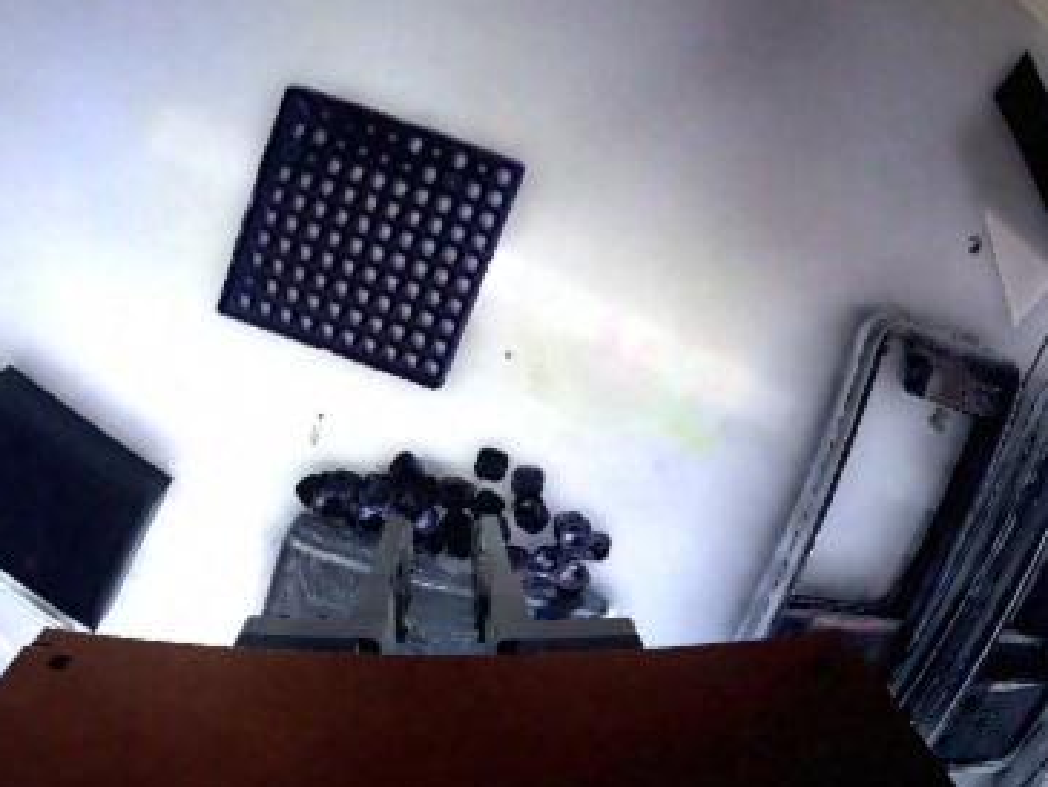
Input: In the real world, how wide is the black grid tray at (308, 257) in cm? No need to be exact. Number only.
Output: 8
